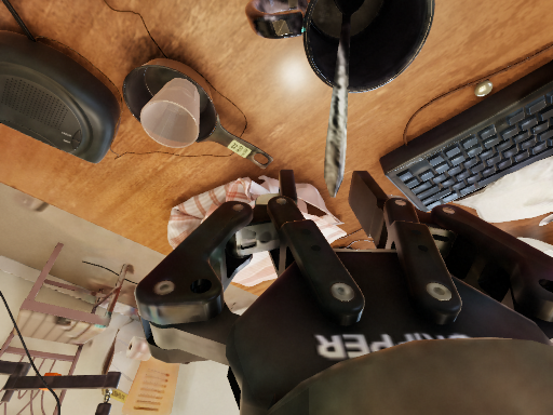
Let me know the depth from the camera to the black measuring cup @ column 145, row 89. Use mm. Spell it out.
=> three hundred eight millimetres
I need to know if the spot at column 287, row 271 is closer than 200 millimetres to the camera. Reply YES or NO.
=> YES
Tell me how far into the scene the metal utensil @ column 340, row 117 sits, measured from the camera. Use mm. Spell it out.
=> two hundred fourteen millimetres
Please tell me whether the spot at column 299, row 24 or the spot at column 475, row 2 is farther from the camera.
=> the spot at column 475, row 2
